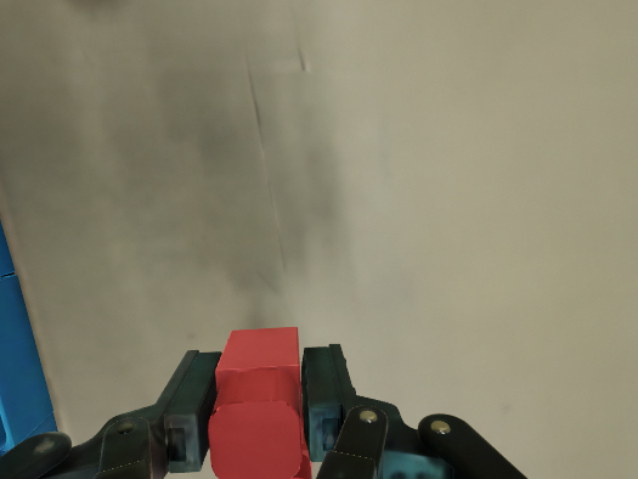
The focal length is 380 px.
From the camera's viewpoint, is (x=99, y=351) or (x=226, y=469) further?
(x=99, y=351)

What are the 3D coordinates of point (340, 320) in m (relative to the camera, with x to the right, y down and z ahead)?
(0.014, 0.055, 0.257)

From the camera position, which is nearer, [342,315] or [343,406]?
[343,406]

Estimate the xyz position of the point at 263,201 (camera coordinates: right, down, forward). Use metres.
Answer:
(-0.036, -0.025, 0.242)

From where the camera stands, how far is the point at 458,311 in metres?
0.264

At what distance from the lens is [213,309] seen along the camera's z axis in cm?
24.8

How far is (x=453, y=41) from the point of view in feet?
0.784

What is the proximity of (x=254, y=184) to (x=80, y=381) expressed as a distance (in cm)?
17.6

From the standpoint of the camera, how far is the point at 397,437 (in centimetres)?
10.5

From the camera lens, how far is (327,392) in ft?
0.417

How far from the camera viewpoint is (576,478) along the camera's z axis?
0.291 m

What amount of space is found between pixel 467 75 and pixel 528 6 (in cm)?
5.5

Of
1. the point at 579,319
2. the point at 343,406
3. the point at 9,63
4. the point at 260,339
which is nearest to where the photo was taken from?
the point at 343,406

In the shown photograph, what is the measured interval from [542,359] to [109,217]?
1.014 ft

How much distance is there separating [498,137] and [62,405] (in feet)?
1.114

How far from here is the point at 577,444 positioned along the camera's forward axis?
11.30 inches

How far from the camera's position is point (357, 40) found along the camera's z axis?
0.233 m
